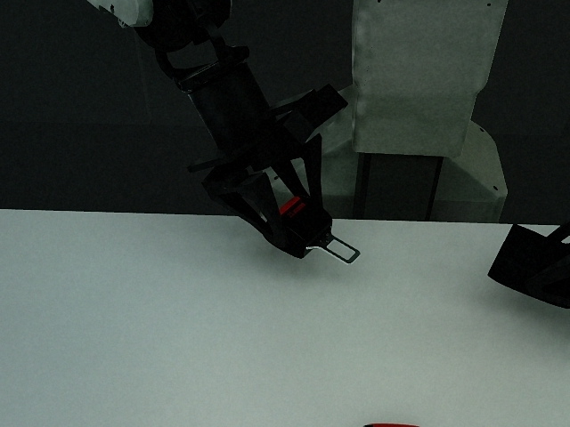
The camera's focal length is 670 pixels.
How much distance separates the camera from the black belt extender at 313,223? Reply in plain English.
0.596 m.
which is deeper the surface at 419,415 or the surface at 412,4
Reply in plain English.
The surface at 412,4 is the farther one.
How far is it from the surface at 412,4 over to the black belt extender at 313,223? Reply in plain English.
The distance is about 0.391 m.
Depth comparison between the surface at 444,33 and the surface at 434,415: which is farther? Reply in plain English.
The surface at 444,33, I'd say.
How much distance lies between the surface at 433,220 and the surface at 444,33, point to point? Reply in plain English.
Looks like 0.540 m.
